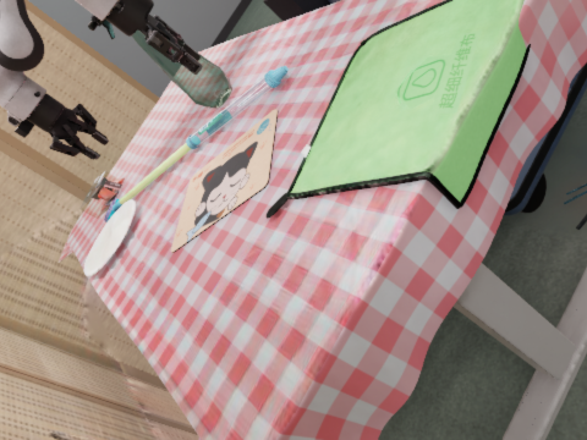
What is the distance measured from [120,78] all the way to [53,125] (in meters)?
0.904

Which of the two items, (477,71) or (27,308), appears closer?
(477,71)

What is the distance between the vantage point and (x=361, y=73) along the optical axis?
2.406 ft

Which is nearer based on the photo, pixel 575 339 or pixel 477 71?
pixel 477 71

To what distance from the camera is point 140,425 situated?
134.7 cm

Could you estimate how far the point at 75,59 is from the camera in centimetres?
192.0

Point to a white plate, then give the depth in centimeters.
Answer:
(107,248), 124.1 centimeters

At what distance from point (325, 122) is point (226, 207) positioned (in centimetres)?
22.4

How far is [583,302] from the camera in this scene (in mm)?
1054

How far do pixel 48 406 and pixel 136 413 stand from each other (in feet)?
0.958

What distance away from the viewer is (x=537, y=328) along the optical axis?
94.0cm

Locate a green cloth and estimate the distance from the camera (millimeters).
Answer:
[423, 100], 583 millimeters

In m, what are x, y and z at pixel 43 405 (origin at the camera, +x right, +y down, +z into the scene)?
(-0.558, 0.414, 1.164)

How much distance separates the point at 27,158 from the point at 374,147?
4.883 feet

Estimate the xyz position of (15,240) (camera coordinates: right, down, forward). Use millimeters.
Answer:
(-911, 66, 1712)

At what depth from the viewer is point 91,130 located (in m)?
1.258

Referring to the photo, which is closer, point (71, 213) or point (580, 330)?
point (580, 330)

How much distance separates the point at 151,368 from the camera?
77.41 inches

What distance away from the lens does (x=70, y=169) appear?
1.810 m

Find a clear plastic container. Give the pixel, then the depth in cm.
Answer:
[107, 201], 143.7 cm
